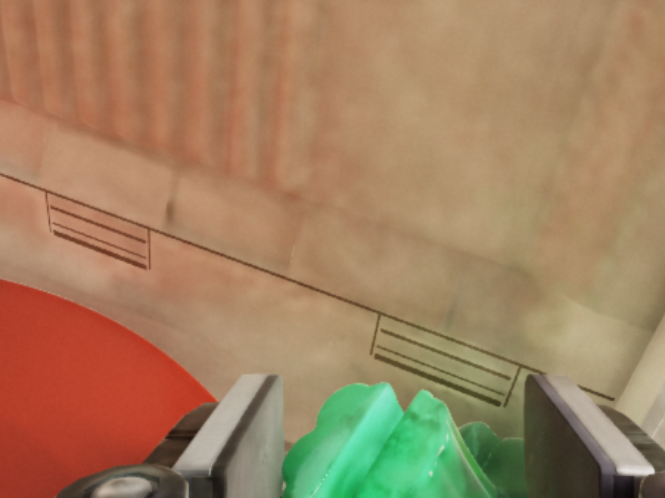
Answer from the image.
Question: How far left or right of the fingertips is the spot at pixel (x=608, y=120), in inches?
Answer: Should be 1.5 inches right.

Question: Self-check: in my camera frame, up or down to aim at the spot at pixel (x=282, y=262)?
Answer: Nudge it up.

Question: With respect to the gripper, is the spot at pixel (x=282, y=262) located on the left or on the right?
Answer: My answer: left.

Question: In the robot's wrist image, does the tool tip move up or down to aim at the spot at pixel (x=608, y=120)?
Answer: Up, toward the spot at pixel (x=608, y=120).

Question: how far do the fingers have to go forward to get to the spot at pixel (x=282, y=262)
Use inches.
Answer: 1.7 inches from the fingertips.

